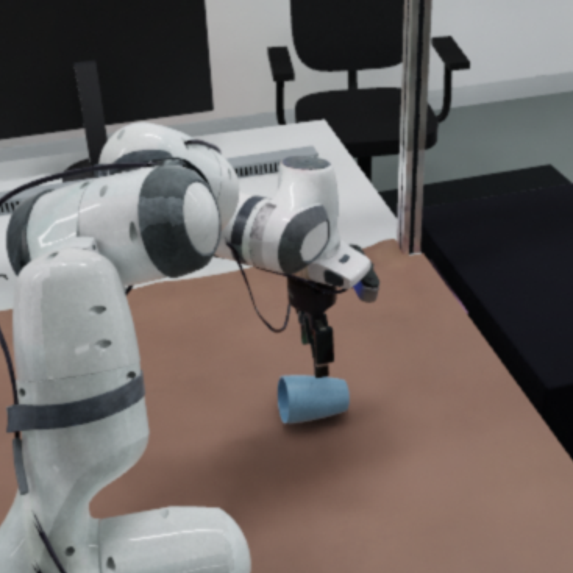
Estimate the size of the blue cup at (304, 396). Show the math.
Physical size ≈ 12.5 cm
Edge pixels: (278, 400), (349, 392)
Size in pixels = sqrt((349 - 278)^2 + (400 - 392)^2) = 71 px
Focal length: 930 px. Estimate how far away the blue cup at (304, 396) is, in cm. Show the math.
Distance = focal length * physical size / size in pixels = 930 * 12.5 / 71 = 163.7 cm
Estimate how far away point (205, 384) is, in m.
1.62
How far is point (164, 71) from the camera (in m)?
2.25
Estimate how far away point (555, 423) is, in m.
1.73
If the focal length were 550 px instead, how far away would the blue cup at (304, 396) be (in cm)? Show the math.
Distance = focal length * physical size / size in pixels = 550 * 12.5 / 71 = 96.8 cm
